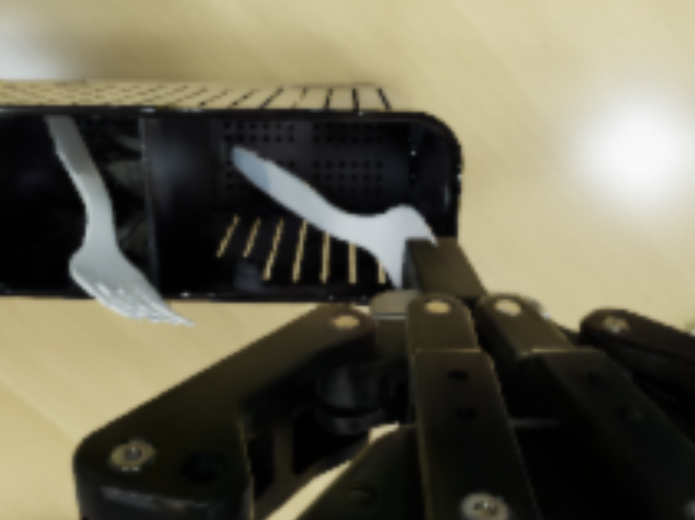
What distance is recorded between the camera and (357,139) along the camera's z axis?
0.30 meters

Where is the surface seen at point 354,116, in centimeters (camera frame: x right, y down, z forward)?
(0.1, -4.2, 19.1)

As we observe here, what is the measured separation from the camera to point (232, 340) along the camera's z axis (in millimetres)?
344

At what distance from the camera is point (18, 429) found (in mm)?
364

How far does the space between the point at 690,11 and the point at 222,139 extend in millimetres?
207

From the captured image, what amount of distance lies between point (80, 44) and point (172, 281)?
13.9 centimetres

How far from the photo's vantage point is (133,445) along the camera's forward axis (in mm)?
85

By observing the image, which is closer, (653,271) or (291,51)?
(291,51)

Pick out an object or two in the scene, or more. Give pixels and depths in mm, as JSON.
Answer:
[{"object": "white fork", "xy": [390, 238], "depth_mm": 194}]

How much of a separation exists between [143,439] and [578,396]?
6.0 centimetres

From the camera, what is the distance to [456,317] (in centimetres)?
12.2

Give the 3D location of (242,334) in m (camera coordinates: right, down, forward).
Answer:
(-0.056, 0.039, 0.342)

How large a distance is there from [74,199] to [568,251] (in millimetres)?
236

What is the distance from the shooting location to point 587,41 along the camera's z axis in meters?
0.29

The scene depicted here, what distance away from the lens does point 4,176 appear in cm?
24.8

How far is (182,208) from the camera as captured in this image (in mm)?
240
